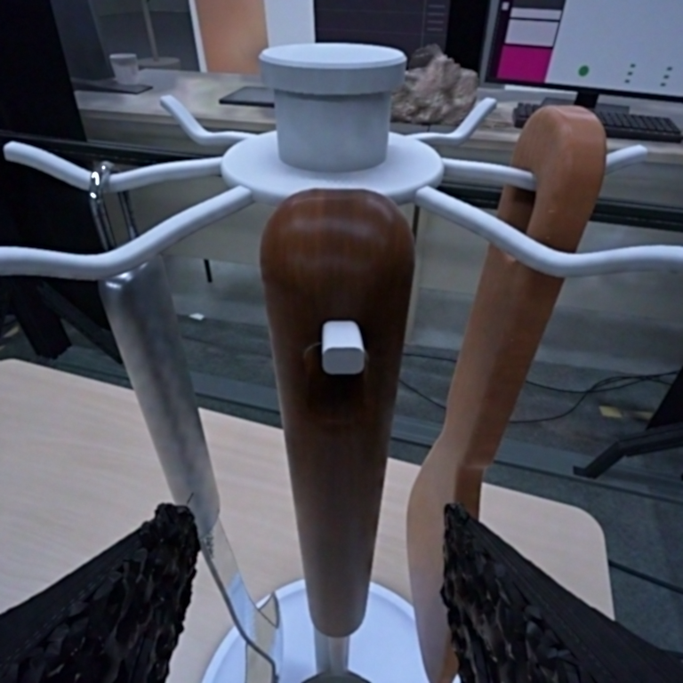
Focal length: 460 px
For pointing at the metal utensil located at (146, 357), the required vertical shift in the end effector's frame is up.
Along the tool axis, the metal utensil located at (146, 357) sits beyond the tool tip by 2 cm.
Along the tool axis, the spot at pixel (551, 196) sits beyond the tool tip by 1 cm.
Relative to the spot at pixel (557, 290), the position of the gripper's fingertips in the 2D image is lower.
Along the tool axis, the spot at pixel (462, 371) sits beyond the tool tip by 5 cm.
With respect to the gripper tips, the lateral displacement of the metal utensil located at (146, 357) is 4 cm left.
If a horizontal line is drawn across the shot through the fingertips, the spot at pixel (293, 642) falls below it.
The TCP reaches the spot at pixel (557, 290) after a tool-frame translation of 5 cm right, 5 cm up and 2 cm forward.
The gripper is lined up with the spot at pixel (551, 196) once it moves 4 cm right and 7 cm up.
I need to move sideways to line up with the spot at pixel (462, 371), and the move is 4 cm right.
